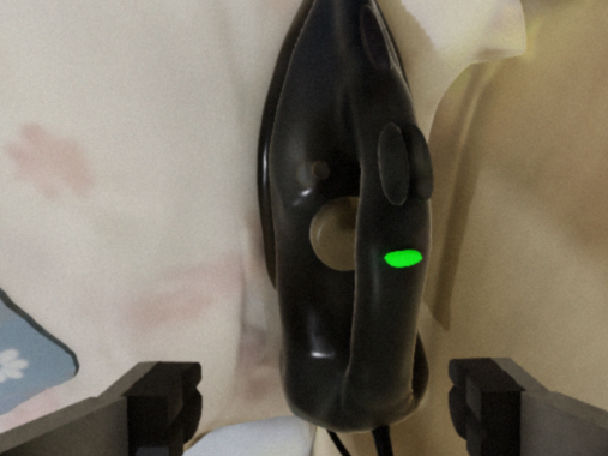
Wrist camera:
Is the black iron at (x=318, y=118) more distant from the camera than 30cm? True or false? False.
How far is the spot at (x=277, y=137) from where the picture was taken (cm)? I'd estimate 17.8cm.
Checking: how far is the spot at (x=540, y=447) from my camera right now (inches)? Somewhere near 2.3in.
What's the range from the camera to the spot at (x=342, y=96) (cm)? It's about 14.5cm away.
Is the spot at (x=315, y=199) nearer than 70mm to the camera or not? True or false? False.
